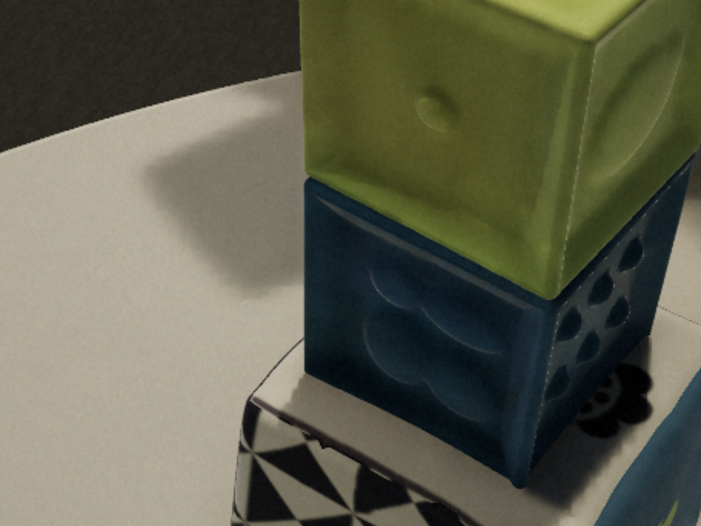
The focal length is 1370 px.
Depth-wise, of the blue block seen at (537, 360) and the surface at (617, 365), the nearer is the blue block seen at (537, 360).
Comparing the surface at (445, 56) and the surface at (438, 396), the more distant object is the surface at (438, 396).
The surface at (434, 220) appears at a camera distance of 237 mm.
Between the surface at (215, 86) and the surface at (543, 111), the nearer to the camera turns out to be the surface at (543, 111).
